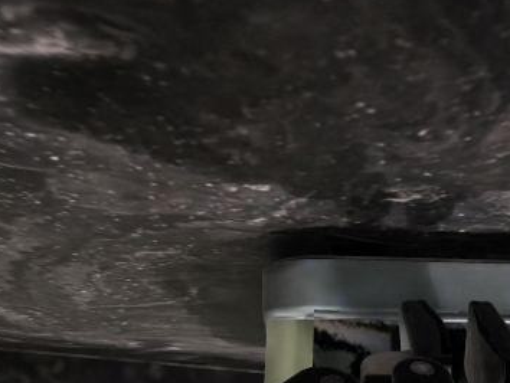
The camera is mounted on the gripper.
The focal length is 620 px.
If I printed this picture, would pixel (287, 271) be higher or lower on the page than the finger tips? Higher.
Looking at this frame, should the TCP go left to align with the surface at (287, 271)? Yep.
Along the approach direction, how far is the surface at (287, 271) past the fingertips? 1.0 inches.
